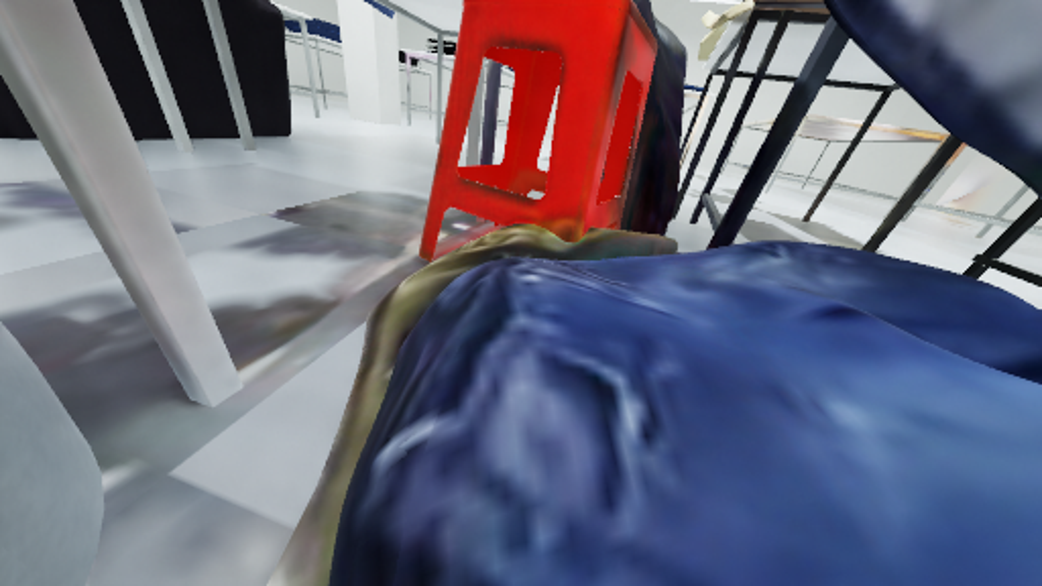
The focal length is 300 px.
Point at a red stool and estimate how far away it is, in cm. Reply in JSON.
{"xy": [615, 57], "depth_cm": 42.1}
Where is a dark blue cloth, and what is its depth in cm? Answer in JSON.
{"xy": [349, 525], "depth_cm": 18.1}
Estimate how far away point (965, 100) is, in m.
0.325
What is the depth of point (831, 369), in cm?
24.0
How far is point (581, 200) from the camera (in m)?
0.480
